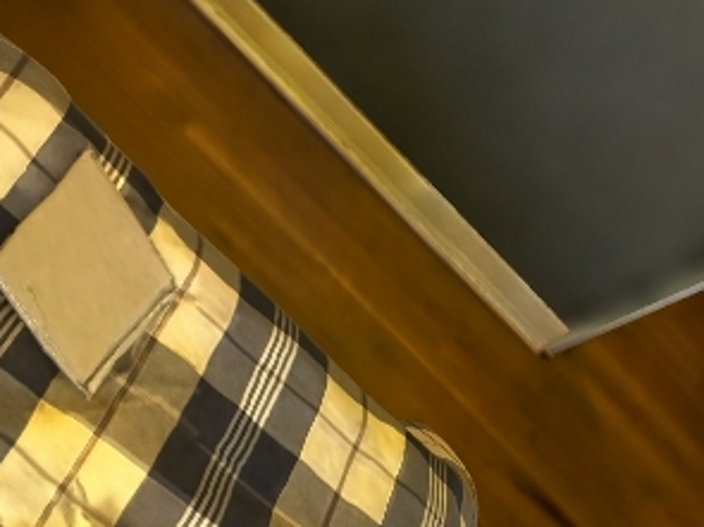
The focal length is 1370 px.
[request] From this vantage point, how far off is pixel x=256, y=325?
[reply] around 1.71m
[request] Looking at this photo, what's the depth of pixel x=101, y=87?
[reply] around 2.59m
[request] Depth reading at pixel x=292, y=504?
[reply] around 1.65m
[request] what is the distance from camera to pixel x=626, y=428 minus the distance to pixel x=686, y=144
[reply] around 0.60m
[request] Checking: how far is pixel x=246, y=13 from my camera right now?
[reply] around 2.85m
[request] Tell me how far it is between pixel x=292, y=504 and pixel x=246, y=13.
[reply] around 1.46m
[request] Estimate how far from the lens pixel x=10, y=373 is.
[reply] around 1.46m
